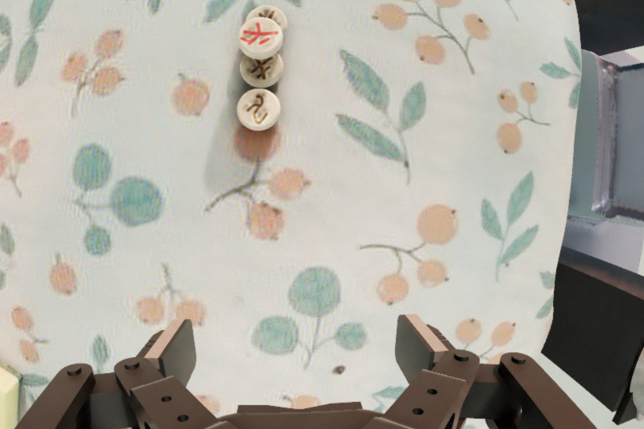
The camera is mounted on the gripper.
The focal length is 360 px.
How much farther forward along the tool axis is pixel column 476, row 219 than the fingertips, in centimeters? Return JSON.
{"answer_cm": 7.1}
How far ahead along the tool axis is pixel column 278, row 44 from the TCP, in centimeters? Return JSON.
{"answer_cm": 4.8}
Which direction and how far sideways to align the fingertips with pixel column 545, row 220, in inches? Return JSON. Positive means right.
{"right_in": 7.1}
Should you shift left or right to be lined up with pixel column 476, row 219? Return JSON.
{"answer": "right"}
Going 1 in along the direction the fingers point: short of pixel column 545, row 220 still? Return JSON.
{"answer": true}
